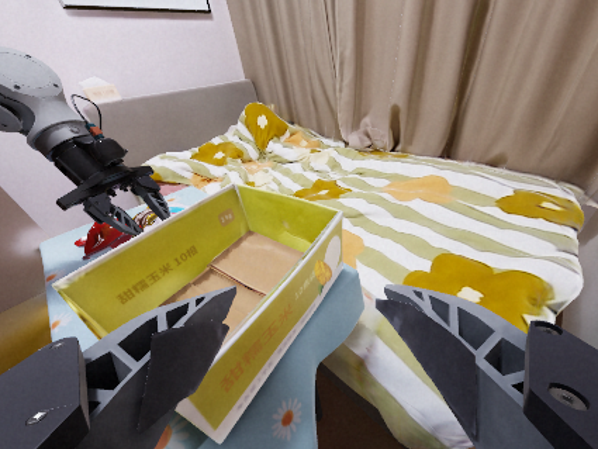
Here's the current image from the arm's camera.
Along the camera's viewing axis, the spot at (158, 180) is 126 centimetres out.
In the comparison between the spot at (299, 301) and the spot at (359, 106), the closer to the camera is the spot at (299, 301).
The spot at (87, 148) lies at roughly 37 centimetres from the camera.
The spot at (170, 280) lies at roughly 42 centimetres from the camera.
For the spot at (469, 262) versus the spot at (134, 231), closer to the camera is the spot at (134, 231).
